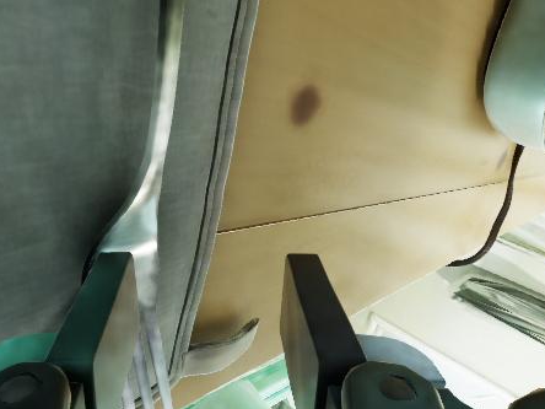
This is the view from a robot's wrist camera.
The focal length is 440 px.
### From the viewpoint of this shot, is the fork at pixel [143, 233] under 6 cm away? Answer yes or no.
no

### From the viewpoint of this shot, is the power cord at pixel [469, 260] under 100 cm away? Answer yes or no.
yes

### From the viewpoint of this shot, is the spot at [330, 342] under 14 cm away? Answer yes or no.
yes

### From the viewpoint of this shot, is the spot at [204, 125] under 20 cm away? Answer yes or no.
yes

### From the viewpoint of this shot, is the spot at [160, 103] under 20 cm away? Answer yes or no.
yes

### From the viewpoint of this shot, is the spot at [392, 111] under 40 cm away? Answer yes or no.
yes

